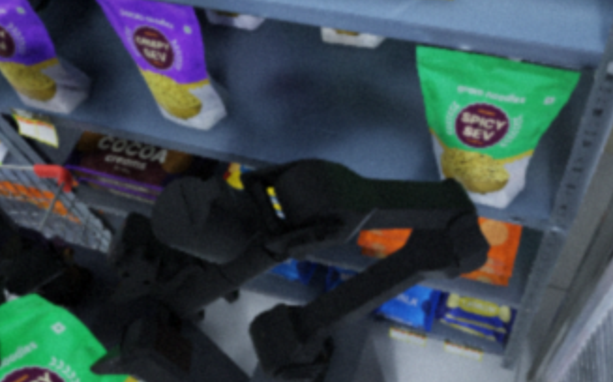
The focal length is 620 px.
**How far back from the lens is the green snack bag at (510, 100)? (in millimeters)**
780 mm

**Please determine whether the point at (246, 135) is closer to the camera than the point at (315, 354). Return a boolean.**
false

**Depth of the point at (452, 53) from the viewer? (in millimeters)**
762 mm

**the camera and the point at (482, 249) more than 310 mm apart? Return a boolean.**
true

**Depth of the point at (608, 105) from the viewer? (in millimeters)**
673 mm

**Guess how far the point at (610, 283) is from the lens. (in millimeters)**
893 mm

